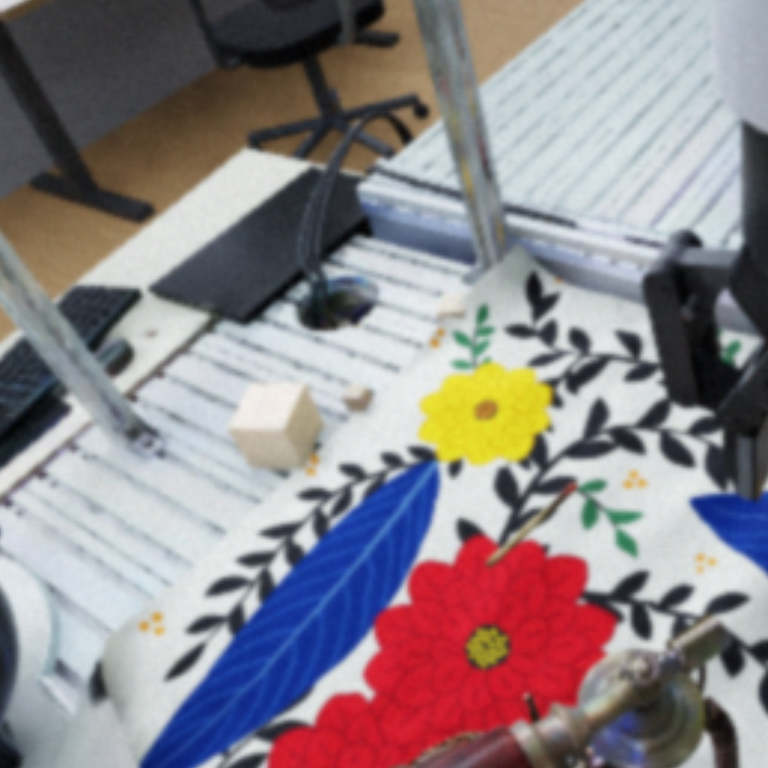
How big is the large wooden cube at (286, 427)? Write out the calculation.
Actual size ~ 9.3 cm
Endpoints: (226, 427), (323, 427)
Size in pixels = 323 - 226 = 97 px
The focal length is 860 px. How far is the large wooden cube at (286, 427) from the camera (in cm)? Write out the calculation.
Depth = focal length * actual size / size in pixels = 860 * 9.3 / 97 = 82.5 cm
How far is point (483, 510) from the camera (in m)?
0.742
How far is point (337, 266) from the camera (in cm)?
107.4
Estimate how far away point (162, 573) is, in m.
0.755
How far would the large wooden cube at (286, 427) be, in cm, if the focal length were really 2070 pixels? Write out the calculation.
Depth = focal length * actual size / size in pixels = 2070 * 9.3 / 97 = 198.5 cm
